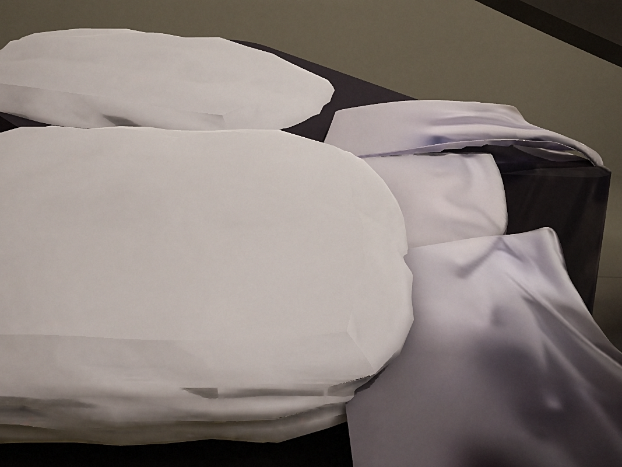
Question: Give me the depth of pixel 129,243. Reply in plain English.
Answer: Approximately 606 millimetres.

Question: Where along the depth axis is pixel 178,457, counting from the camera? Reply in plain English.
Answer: It's roughly 543 millimetres from the lens.

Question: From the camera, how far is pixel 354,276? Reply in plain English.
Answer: Depth: 587 millimetres.

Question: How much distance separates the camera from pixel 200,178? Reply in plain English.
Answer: It's 672 millimetres away.

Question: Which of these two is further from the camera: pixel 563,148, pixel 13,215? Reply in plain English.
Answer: Pixel 563,148 is more distant.

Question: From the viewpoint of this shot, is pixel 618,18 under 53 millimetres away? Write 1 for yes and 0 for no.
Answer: 0

